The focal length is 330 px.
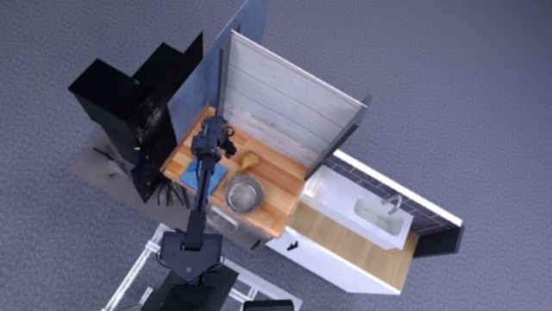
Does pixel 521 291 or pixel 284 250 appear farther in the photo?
pixel 521 291

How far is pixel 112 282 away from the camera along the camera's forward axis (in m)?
1.404

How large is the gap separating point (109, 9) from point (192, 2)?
1.510 ft

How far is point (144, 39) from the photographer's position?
1.847m

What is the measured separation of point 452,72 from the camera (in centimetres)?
220.1

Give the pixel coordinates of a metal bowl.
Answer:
(248, 189)

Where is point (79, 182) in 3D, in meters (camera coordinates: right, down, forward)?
(-0.890, 0.123, 1.519)

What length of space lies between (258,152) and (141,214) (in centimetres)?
75.5

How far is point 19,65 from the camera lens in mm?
1659

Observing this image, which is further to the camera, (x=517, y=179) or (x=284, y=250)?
(x=517, y=179)

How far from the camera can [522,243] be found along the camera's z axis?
1845 millimetres

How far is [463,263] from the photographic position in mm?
1735

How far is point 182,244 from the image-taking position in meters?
0.579

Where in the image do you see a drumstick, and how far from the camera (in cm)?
(253, 161), 104.4 cm

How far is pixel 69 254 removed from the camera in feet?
4.626

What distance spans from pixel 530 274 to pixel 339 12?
73.92 inches

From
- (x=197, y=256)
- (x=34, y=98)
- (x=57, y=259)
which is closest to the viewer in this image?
(x=197, y=256)

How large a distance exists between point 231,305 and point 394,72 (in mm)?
1633

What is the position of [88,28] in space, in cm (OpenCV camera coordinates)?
(-101.0, -68.1, 180.4)
